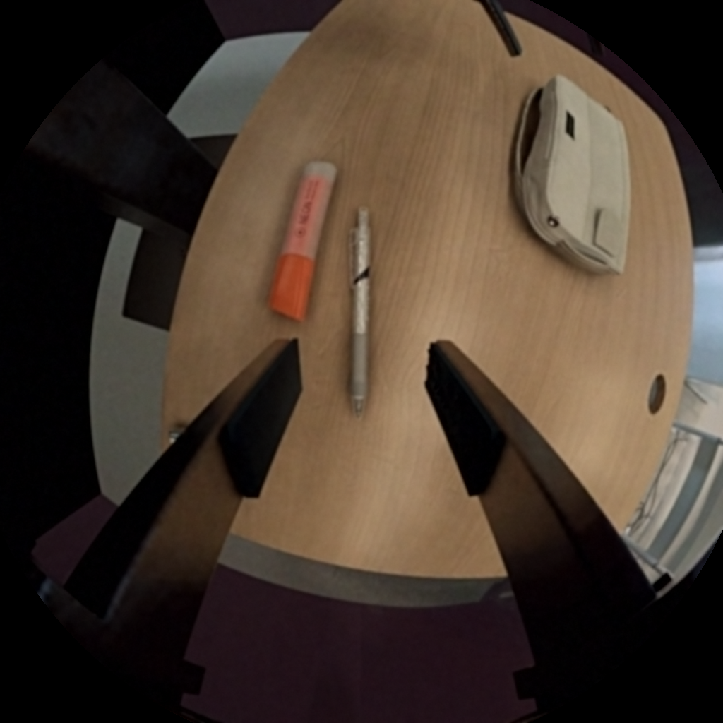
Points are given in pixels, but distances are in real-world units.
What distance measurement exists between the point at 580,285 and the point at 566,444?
143mm

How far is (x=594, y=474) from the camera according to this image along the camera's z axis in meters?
0.200

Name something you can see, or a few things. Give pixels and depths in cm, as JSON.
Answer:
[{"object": "clear grey pen", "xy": [358, 368], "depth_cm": 17.8}, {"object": "orange highlighter", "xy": [311, 200], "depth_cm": 16.1}, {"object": "beige fabric pencil case", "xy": [588, 233], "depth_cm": 14.3}]

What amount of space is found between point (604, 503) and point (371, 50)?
22.38 inches

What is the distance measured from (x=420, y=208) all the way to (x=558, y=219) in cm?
10.1

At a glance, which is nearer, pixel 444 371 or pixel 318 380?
pixel 444 371

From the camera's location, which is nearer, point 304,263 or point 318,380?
point 304,263

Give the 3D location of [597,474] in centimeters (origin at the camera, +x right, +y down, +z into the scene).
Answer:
(25.3, 12.2, 20.0)

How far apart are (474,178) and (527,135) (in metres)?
0.091

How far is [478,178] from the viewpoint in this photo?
170 mm

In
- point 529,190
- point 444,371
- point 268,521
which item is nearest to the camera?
point 444,371

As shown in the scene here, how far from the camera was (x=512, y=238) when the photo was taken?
17.6 cm

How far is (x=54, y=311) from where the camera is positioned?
1.892 feet

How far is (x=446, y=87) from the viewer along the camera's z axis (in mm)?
157

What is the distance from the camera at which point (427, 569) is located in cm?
21.1

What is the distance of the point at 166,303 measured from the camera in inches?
22.36

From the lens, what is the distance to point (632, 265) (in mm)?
174

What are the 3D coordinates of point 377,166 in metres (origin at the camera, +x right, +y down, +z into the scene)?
(0.012, -0.146, 0.171)
